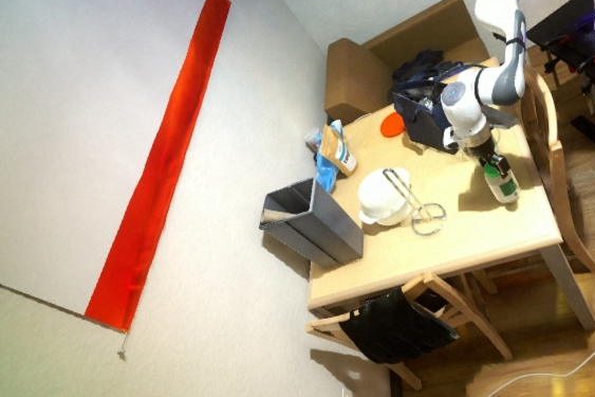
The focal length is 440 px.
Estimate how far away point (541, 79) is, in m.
1.48
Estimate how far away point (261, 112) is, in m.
1.86
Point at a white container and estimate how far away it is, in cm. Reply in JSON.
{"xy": [405, 206], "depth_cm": 158.6}
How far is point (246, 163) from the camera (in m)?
1.65
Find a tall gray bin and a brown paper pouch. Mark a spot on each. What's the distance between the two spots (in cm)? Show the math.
Tall gray bin: pixel (321, 228), depth ≈ 146.5 cm
Brown paper pouch: pixel (344, 160), depth ≈ 185.8 cm
Offset across the image ≈ 26.0 cm
Depth offset = 185.8 − 146.5 = 39.3 cm
Total distance = √(offset across the image² + depth offset²) = √(26.0² + 39.3²) = 47.1 cm
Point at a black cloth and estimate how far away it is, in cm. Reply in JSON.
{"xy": [393, 338], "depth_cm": 141.7}
